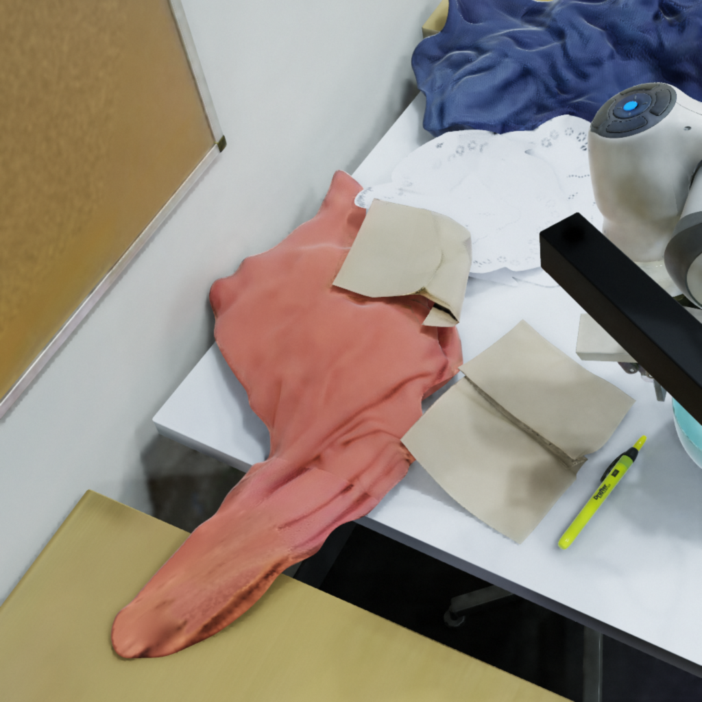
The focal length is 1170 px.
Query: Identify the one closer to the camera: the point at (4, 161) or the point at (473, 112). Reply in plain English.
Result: Between the point at (4, 161) and the point at (473, 112), the one closer to the camera is the point at (4, 161).
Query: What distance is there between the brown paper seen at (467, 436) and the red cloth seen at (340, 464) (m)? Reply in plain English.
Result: Going straight from the brown paper seen at (467, 436) to the red cloth seen at (340, 464) covers 0.14 m.
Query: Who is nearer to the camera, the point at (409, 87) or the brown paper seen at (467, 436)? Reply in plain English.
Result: Between the brown paper seen at (467, 436) and the point at (409, 87), the nearer to the camera turns out to be the brown paper seen at (467, 436).
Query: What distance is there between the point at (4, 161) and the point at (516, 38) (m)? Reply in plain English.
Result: In the real scene, the point at (4, 161) and the point at (516, 38) are separated by 0.80 m, point to point.
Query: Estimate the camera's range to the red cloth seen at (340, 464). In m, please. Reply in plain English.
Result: The range from the camera to the red cloth seen at (340, 464) is 1.16 m.
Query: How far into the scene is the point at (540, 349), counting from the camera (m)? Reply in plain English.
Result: The camera is separated from the point at (540, 349) by 1.29 m.
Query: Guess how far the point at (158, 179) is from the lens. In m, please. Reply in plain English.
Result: Measured from the camera, the point at (158, 179) is 1.25 m away.
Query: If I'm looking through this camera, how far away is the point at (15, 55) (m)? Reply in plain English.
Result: The depth of the point at (15, 55) is 1.02 m.
